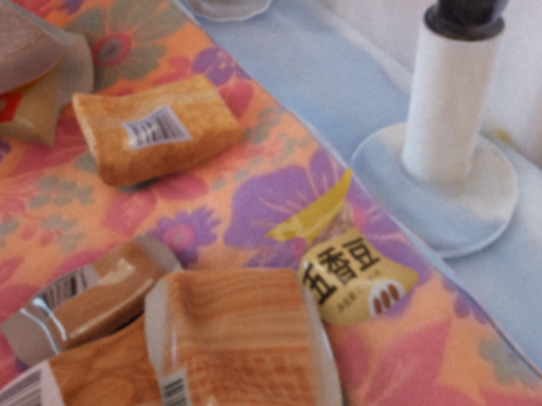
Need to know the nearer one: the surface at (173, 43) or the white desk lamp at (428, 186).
white desk lamp at (428, 186)
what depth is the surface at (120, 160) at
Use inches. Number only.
13.2
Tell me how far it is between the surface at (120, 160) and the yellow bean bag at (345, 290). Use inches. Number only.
6.1
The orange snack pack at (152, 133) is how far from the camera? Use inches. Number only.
13.3
